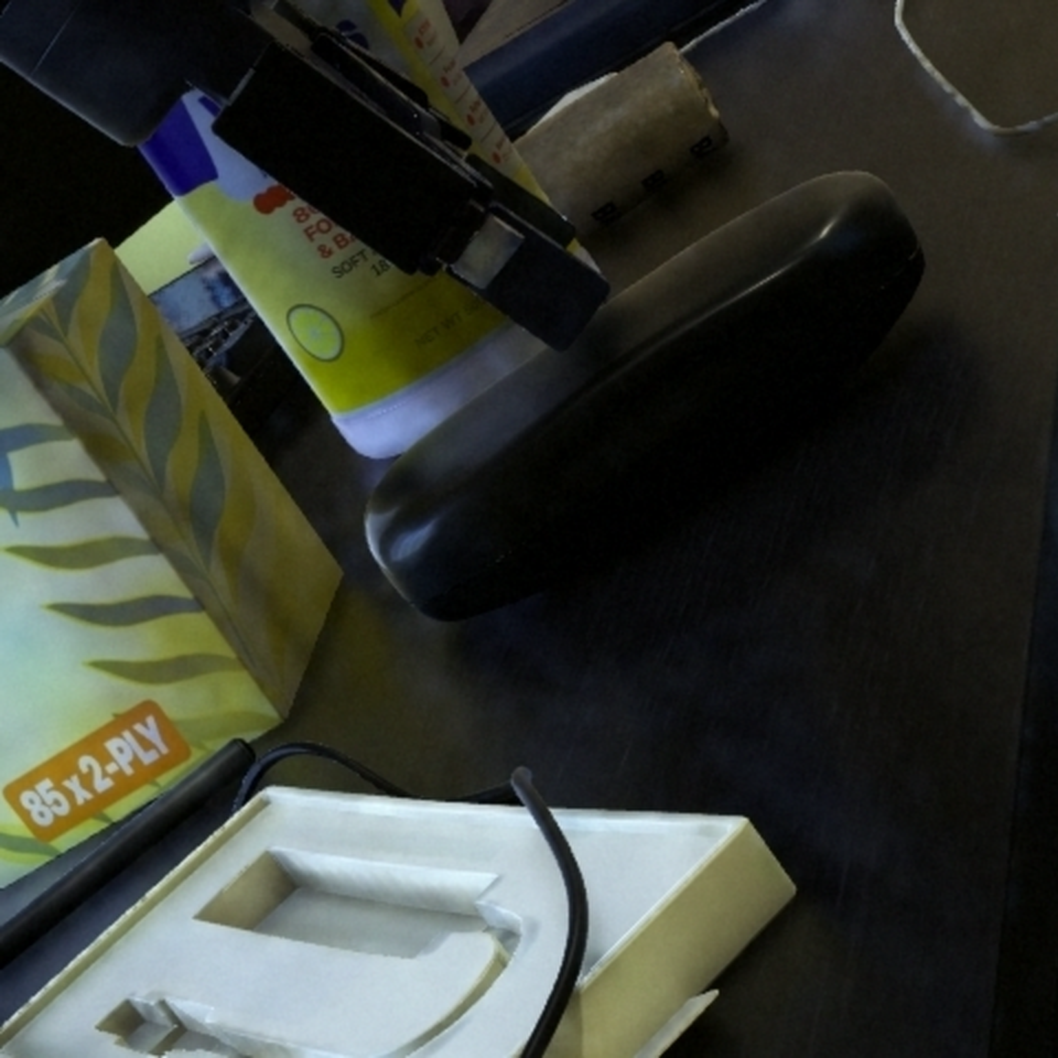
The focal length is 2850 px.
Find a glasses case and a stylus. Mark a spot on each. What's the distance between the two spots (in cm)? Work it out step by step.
Glasses case: pixel (695, 408), depth ≈ 73.0 cm
Stylus: pixel (210, 779), depth ≈ 76.5 cm
Difference in the image plane ≈ 16.3 cm
Depth difference = 76.5 - 73.0 = 3.5 cm
Straight-line distance = √(difference in the image plane² + depth difference²) = √(16.3² + 3.5²) = 16.7 cm
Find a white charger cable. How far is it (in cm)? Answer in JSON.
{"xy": [1001, 131], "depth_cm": 87.1}
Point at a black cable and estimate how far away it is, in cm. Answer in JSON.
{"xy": [574, 882], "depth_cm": 50.7}
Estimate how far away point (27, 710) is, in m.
0.79
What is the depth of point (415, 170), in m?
0.68
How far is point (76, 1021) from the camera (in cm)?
62.5
